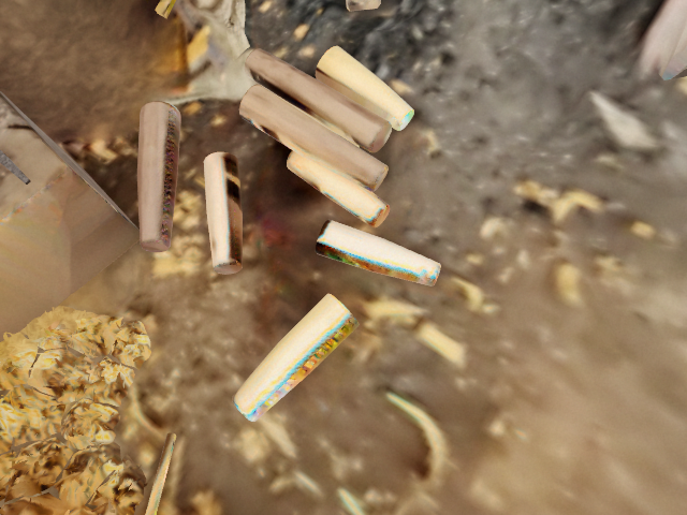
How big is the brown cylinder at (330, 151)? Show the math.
Physical size ≈ 19.6 cm
Endpoints: (243, 96), (380, 183)
Size in pixels = √((380 − 243)² + (183 − 96)²) = 162 px
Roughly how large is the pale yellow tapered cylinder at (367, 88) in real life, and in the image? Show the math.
Physical size ≈ 13.8 cm
Endpoints: (321, 58), (412, 118)
Size in pixels = √((412 − 321)² + (118 − 58)²) = 109 px
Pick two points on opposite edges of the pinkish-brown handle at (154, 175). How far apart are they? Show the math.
Physical size ≈ 4.6 cm
Endpoints: (137, 175), (176, 177)
Size in pixels = √((176 − 137)² + (177 − 175)²) = 39 px
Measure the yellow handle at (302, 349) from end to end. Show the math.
Physical size ≈ 15.1 cm
Endpoints: (240, 412), (345, 306)
Size in pixels = √((345 − 240)² + (412 − 306)²) = 149 px
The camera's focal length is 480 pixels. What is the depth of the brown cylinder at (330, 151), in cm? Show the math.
Depth = focal length × physical size / size in pixels = 480 × 19.6 / 162 = 58.1 cm
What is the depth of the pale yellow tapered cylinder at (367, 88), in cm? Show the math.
Depth = focal length × physical size / size in pixels = 480 × 13.8 / 109 = 60.8 cm
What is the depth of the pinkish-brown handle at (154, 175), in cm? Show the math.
Depth = focal length × physical size / size in pixels = 480 × 4.6 / 39 = 56.6 cm
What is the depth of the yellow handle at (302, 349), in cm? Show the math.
Depth = focal length × physical size / size in pixels = 480 × 15.1 / 149 = 48.6 cm
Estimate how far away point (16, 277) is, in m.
0.50
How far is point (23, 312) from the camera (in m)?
0.54
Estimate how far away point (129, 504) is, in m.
0.48
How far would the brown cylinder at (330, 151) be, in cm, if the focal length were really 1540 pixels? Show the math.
Depth = focal length × physical size / size in pixels = 1540 × 19.6 / 162 = 186.3 cm
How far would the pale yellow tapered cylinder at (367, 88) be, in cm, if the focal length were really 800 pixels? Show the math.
Depth = focal length × physical size / size in pixels = 800 × 13.8 / 109 = 101.3 cm
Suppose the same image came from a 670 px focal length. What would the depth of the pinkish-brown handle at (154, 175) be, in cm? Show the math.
Depth = focal length × physical size / size in pixels = 670 × 4.6 / 39 = 79.0 cm
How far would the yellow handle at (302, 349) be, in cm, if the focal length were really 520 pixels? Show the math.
Depth = focal length × physical size / size in pixels = 520 × 15.1 / 149 = 52.7 cm
